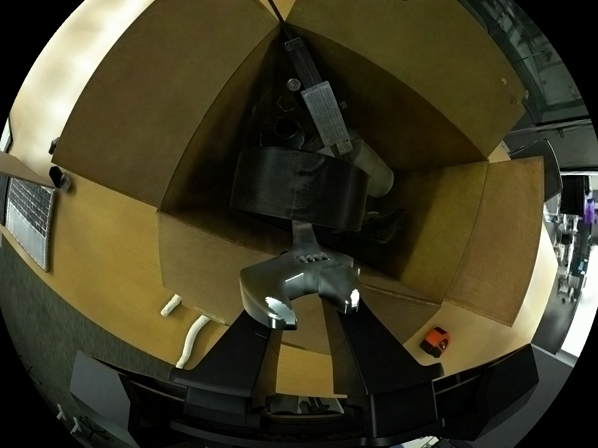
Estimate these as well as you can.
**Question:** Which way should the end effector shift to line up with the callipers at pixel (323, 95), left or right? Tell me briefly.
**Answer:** Should be right.

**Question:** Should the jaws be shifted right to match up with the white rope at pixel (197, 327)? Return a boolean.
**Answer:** false

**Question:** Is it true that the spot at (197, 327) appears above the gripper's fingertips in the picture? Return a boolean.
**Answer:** False.

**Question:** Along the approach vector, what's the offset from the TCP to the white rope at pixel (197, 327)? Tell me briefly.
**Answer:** About 2.9 centimeters.

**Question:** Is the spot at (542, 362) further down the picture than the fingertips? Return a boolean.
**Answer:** True.

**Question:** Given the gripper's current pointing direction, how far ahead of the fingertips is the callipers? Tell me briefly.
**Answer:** Roughly 12.1 centimeters ahead of the tips.

